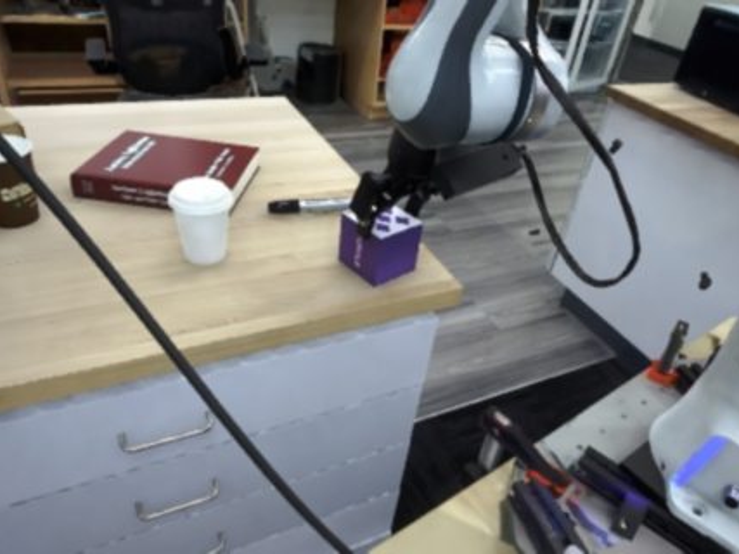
> Depth of the white paper cup at (205,250) from the viewer in millimeters?
It's 758 mm away.
> Going by depth from the camera, is point (471,283) the nearer one relative to point (507,354)?
No.
> is point (324,508) further away than 500 mm from cam
Yes.
> Tell me the distance from the viewpoint to point (533,539). (Unit: millimeters)
Somewhere near 486 mm.
